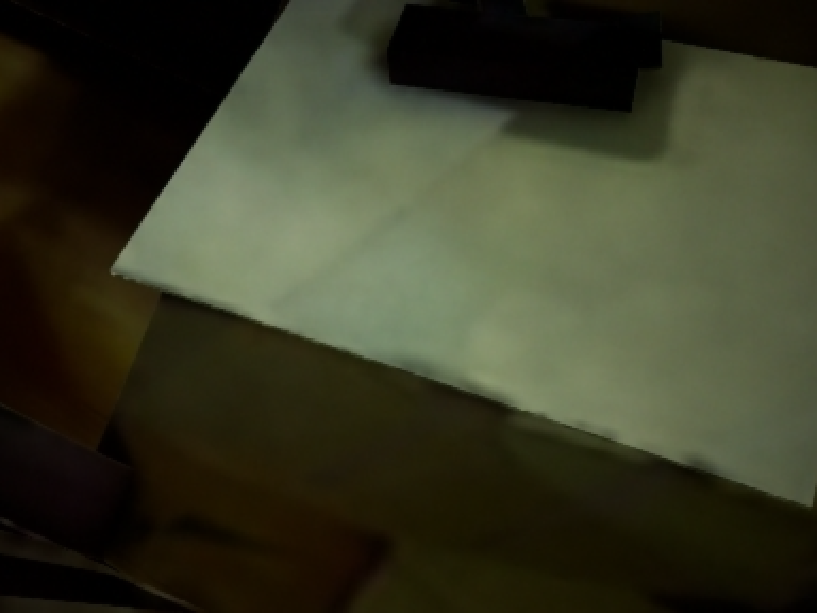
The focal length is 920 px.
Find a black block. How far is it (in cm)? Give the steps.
Position in the image: (522, 43)
Edges: (389, 41), (661, 63)
Size in pixels = sqrt((661 - 389)^2 + (63 - 41)^2) = 273 px
Real size: about 12.7 cm
Distance from the camera = focal length * real size / size in pixels = 920 * 12.7 / 273 = 42.8 cm
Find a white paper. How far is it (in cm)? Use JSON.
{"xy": [462, 279], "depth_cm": 39.5}
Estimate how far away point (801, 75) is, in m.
0.429
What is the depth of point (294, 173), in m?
0.442
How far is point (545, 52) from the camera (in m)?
0.430
